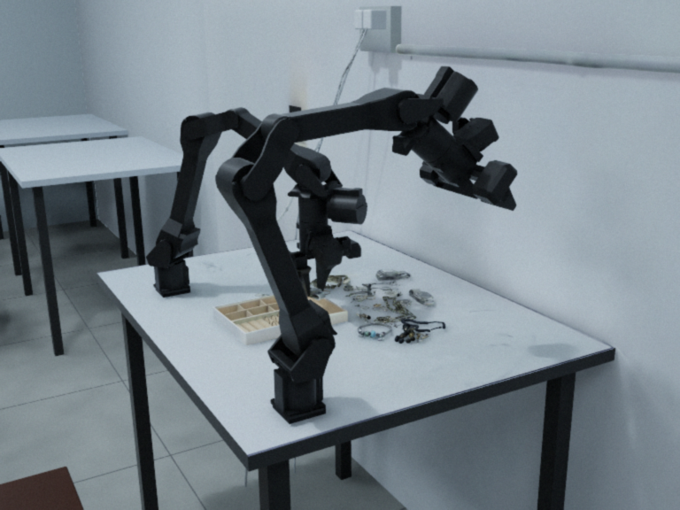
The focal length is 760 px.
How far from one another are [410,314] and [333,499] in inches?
34.76

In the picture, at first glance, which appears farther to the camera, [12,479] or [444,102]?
[12,479]

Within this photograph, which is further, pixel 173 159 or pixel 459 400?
pixel 173 159

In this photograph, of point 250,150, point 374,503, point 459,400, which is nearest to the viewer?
point 250,150

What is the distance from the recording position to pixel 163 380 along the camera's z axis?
2.89 m

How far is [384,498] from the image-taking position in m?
2.16

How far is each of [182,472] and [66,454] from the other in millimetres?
403

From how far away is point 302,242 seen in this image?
4.821 feet

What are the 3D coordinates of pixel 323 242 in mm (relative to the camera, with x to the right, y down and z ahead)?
(-31, -24, 1439)

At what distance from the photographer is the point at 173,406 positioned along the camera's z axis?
8.834ft

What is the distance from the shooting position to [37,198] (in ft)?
9.59

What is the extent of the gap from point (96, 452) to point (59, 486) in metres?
0.97

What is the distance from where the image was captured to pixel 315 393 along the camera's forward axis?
3.714ft

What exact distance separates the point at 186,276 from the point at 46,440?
1184 mm

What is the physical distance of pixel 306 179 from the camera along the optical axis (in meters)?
1.41

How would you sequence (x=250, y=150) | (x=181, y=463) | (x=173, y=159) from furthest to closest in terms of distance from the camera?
(x=173, y=159)
(x=181, y=463)
(x=250, y=150)

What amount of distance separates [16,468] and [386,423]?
1.65m

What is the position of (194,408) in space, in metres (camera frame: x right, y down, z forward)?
(-0.516, 0.544, 2.679)

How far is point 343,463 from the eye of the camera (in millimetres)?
2240

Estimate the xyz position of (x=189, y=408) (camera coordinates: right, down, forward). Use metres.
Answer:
(-0.534, 0.544, 2.679)

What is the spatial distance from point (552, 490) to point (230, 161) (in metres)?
0.90

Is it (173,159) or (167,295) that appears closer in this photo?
(167,295)

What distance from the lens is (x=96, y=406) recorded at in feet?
8.86
